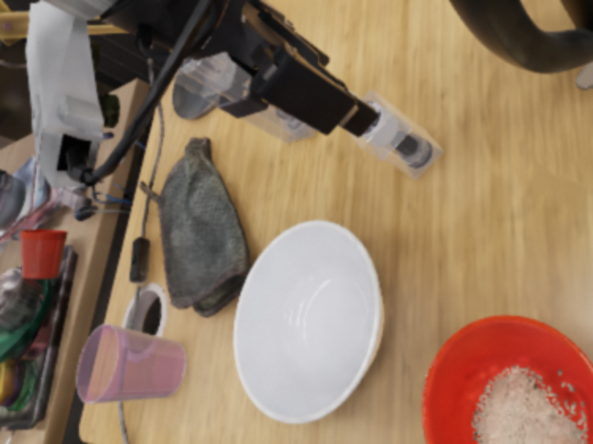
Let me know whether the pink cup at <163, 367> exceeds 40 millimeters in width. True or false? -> true
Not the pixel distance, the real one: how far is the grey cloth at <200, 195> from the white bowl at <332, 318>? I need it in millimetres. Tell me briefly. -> It comes to 249 millimeters.
